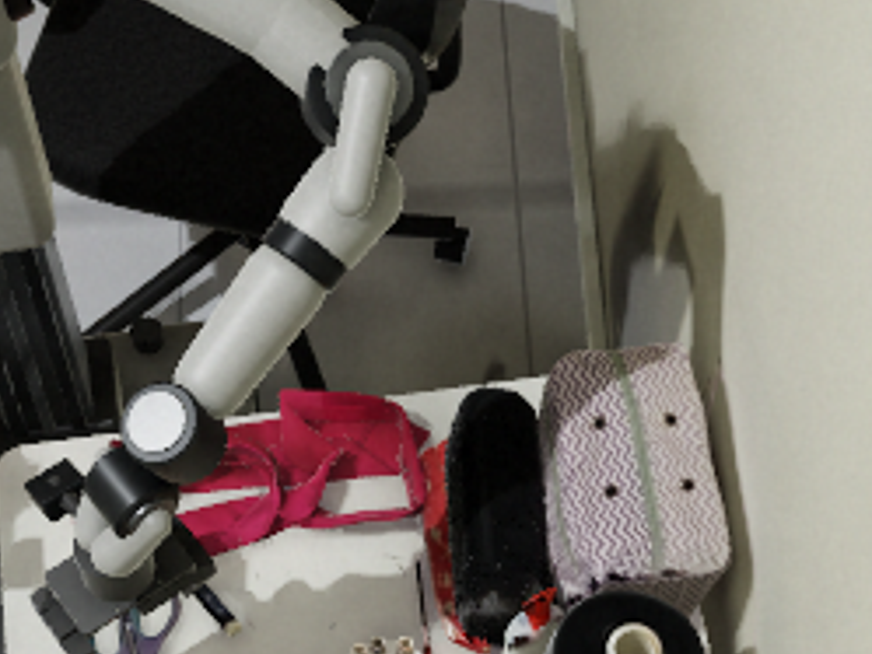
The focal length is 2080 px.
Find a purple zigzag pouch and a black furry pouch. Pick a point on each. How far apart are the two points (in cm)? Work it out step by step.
Purple zigzag pouch: pixel (656, 494), depth ≈ 171.6 cm
Black furry pouch: pixel (516, 536), depth ≈ 173.1 cm
Gap in the image plane ≈ 12.0 cm
Depth gap = 173.1 - 171.6 = 1.5 cm
Straight-line distance = √(gap in the image plane² + depth gap²) = √(12.0² + 1.5²) = 12.1 cm
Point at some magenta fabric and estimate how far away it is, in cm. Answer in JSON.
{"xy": [362, 431], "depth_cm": 189.2}
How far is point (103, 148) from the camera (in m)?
2.354
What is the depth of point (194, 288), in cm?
283.2
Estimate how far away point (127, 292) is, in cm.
283.1
